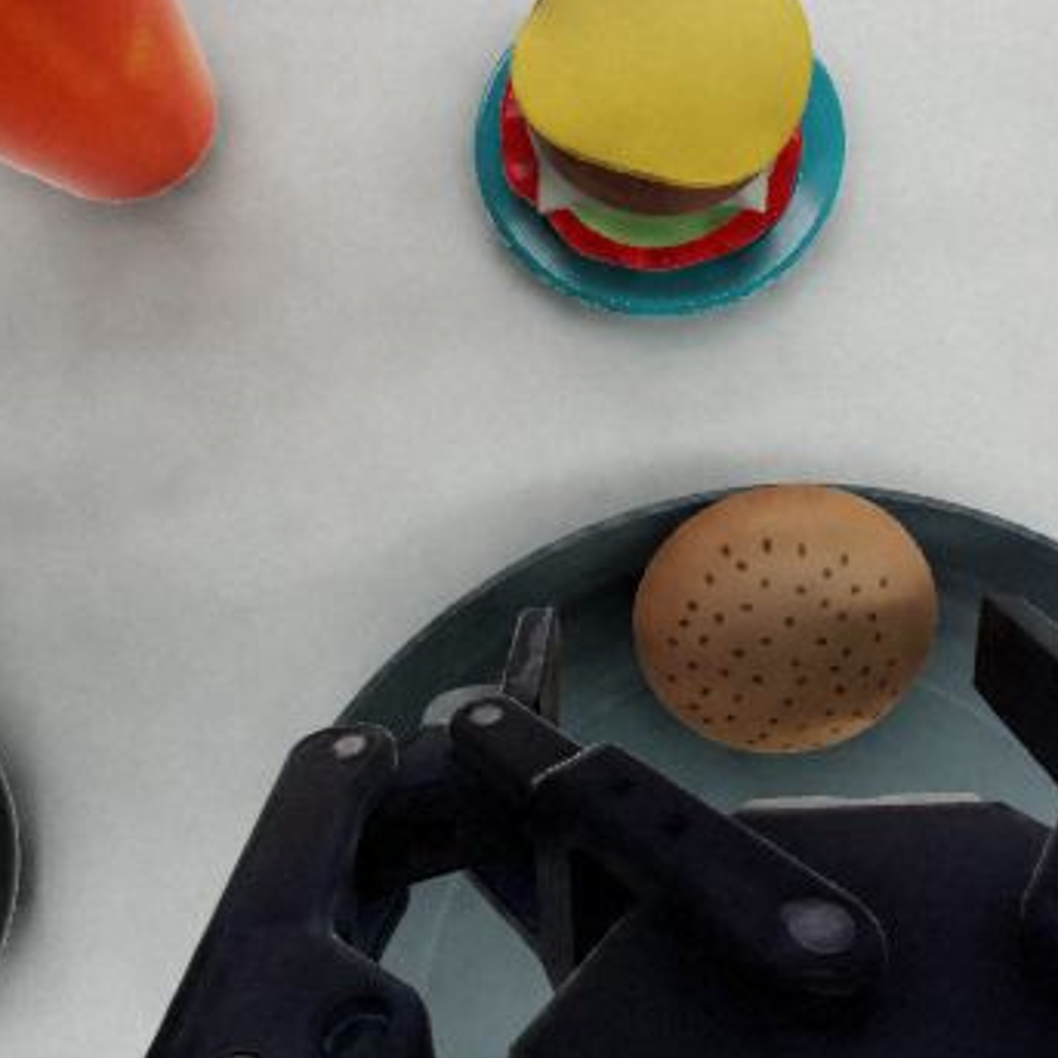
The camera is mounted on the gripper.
For a 12 centimetres opening, is the toy burger top bun narrow enough? Return a boolean. True
